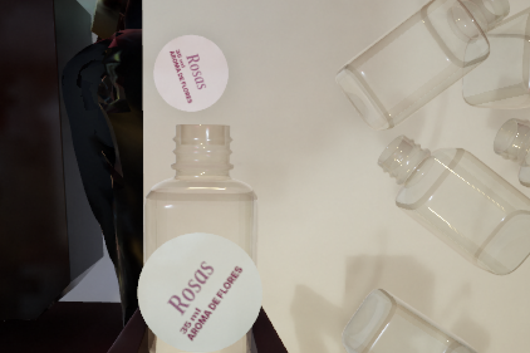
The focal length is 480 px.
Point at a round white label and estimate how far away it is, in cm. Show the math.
Location: (192, 283)
Opposite edges: (138, 292), (262, 292)
Size in the image = 262 − 138 = 124 px
True size ≈ 3.0 cm
Distance from the camera = focal length × true size / size in the image = 480 × 3.0 / 124 = 11.6 cm
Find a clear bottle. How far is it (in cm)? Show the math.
Location: (194, 200)
Opposite edges: (145, 196), (257, 196)
Size in the image = 257 − 145 = 112 px
True size ≈ 2.7 cm
Distance from the camera = focal length × true size / size in the image = 480 × 2.7 / 112 = 11.6 cm
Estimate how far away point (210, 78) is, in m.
0.192
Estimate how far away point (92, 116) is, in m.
0.424
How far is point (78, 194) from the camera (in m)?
0.839
